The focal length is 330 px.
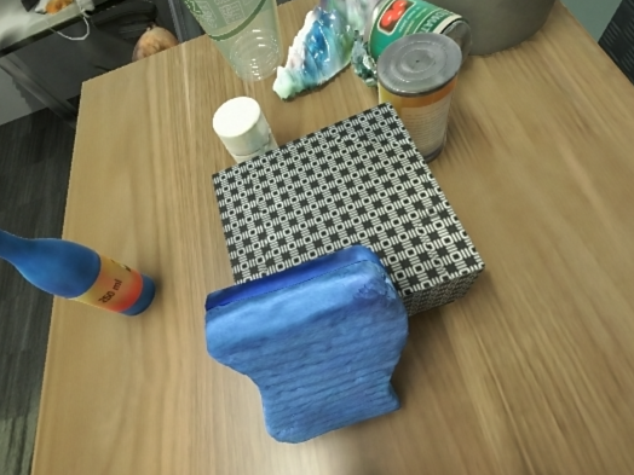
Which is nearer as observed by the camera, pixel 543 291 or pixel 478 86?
pixel 543 291

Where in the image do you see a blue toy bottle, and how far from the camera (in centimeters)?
[111,282], 20.3 centimeters

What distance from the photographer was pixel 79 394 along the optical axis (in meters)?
0.218

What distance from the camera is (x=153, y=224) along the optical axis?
0.888 ft

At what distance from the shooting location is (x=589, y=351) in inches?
6.62

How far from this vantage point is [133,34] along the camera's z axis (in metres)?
1.250

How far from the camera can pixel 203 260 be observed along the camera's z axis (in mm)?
244

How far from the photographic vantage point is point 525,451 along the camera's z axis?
0.154 meters

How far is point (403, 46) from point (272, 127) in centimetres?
12.5

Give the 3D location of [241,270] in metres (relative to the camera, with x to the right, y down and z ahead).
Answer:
(-0.039, 0.018, 0.165)

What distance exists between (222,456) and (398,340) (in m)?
0.141

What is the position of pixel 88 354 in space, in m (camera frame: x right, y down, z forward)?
(-0.167, 0.087, 0.230)

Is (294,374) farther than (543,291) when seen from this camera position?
No

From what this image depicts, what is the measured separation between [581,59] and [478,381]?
0.242 m

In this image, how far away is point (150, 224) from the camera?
27.1cm

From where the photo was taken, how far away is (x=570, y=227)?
0.199 meters

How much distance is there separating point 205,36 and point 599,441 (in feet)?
1.493

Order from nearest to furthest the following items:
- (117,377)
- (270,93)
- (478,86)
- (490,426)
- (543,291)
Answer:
(490,426), (543,291), (117,377), (478,86), (270,93)
